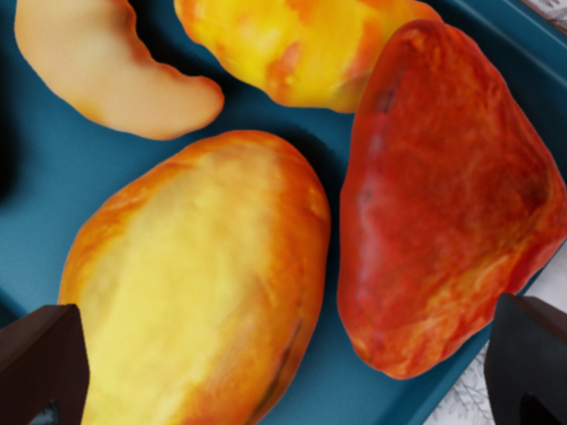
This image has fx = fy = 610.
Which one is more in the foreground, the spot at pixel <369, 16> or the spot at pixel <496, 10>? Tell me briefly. Looks like the spot at pixel <369, 16>.
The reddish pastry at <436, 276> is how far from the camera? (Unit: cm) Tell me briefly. 24.0 centimeters.
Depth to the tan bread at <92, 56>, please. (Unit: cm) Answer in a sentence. It's roughly 25.4 centimeters from the lens.
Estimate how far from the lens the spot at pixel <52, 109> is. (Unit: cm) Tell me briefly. Close to 28.9 centimeters.
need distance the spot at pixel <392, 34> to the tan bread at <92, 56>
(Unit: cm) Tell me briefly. approx 12.4 centimeters
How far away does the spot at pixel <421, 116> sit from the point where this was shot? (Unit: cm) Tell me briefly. 23.1 centimeters or so.
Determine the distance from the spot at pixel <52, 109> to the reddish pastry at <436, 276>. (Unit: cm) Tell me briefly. Around 19.1 centimeters, point to point.
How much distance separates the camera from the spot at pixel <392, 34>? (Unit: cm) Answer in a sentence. I'd estimate 24.5 centimeters.
